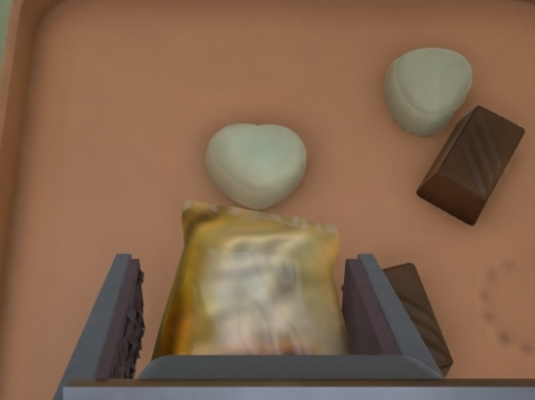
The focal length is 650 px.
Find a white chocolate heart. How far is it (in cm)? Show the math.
Pixel: (440, 83)
Edges: (398, 123), (450, 50)
Apparent size = √((450 - 398)² + (123 - 50)²) = 90 px
True size ≈ 3.2 cm
Depth = focal length · true size / apparent size = 650 · 3.2 / 90 = 23.1 cm
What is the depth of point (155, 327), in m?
0.204
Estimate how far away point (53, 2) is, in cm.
24.9
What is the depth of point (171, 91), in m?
0.238
